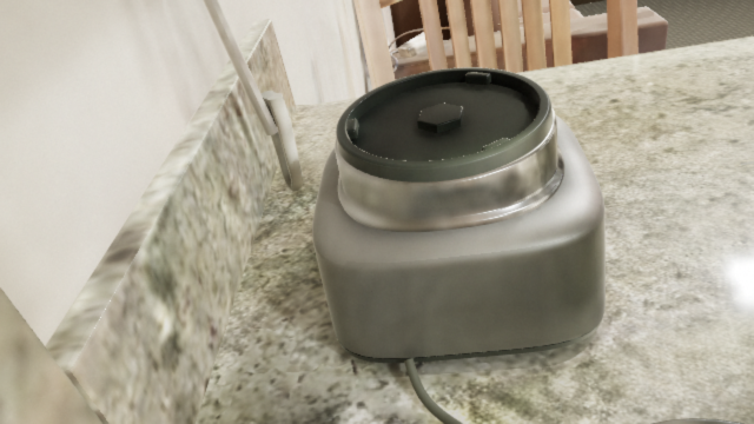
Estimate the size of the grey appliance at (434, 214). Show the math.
Physical size ≈ 15.5 cm
Endpoints: (312, 225), (604, 201)
Size in the image = √((604 − 312)² + (225 − 201)²) = 293 px
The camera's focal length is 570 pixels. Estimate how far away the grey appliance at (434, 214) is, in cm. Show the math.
Depth = focal length × physical size ÷ size in the image = 570 × 15.5 ÷ 293 = 30.2 cm
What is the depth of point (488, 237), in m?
0.282
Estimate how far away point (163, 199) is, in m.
0.325
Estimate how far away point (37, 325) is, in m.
0.240
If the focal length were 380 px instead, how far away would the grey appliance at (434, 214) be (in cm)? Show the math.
Depth = focal length × physical size ÷ size in the image = 380 × 15.5 ÷ 293 = 20.1 cm
